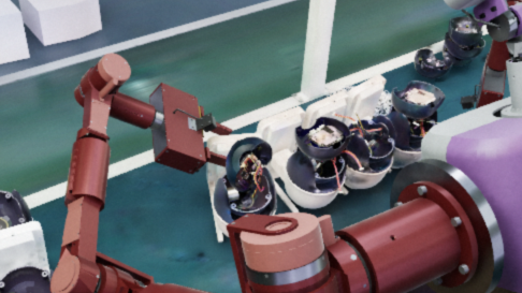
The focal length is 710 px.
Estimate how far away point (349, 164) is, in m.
1.42
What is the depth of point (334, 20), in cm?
210.3
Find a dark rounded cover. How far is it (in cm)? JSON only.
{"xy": [421, 107], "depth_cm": 141.0}
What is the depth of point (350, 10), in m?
2.16
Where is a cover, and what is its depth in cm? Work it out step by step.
Position in the image: (241, 165)
Opposite edges: (229, 182), (261, 139)
Size in the image = √((261 − 229)² + (182 − 139)²) = 54 px
True size ≈ 9.6 cm
Depth = focal length × true size / size in the image = 710 × 9.6 / 54 = 126.2 cm
